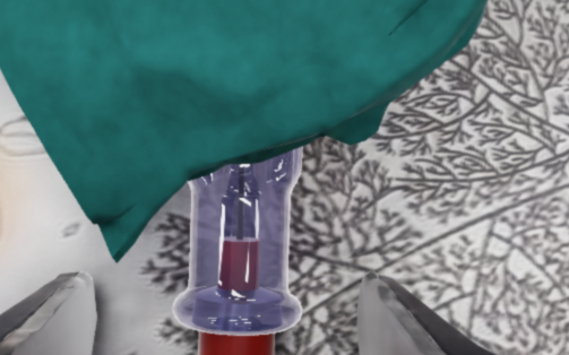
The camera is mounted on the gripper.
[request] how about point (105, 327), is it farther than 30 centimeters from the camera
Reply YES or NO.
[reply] NO
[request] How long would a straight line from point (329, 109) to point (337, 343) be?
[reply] They're about 6.8 centimeters apart.
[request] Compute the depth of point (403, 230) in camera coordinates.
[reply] It's roughly 15.5 centimeters from the lens.
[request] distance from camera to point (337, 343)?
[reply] 15.6 centimeters from the camera.
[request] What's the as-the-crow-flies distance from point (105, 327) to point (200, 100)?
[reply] Approximately 6.3 centimeters.
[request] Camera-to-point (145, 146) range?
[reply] It's about 11.3 centimeters away.
